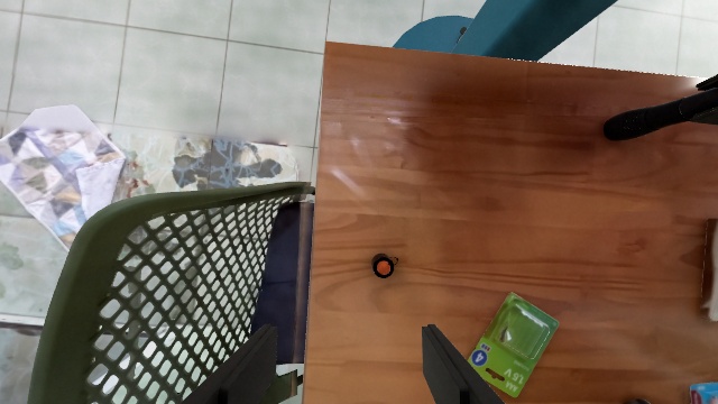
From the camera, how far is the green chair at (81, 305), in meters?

Roughly 0.227 meters.

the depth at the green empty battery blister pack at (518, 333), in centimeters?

Approximately 27.8 centimeters.

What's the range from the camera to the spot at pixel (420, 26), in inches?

It's roughly 30.5 inches from the lens.

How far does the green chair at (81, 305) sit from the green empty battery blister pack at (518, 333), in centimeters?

About 51.1 centimeters, straight-line.

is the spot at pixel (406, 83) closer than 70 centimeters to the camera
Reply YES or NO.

YES.

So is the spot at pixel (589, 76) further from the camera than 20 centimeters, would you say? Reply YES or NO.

YES.

